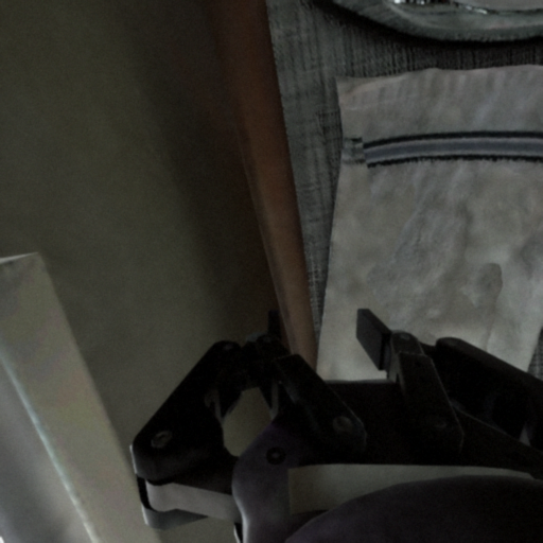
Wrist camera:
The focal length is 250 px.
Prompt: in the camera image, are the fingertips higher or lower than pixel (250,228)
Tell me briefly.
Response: In the camera image, the fingertips appear lower than pixel (250,228).

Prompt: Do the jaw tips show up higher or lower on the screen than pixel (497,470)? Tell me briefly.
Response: In the shot, the jaw tips appear higher than pixel (497,470).

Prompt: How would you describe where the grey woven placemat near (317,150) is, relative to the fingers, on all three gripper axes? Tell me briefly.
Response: It's 0.2cm right, 11.5cm up and 3.7cm forward.

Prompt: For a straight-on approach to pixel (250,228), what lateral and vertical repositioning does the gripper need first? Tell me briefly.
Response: Shift it 7.2cm left and 3.9cm up.

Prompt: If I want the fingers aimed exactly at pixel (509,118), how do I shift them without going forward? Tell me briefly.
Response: Slide 11.6cm right and 12.8cm up.

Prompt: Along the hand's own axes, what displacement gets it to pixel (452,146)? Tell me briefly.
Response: Looks like 8.5cm right, 11.3cm up and 1.7cm forward.

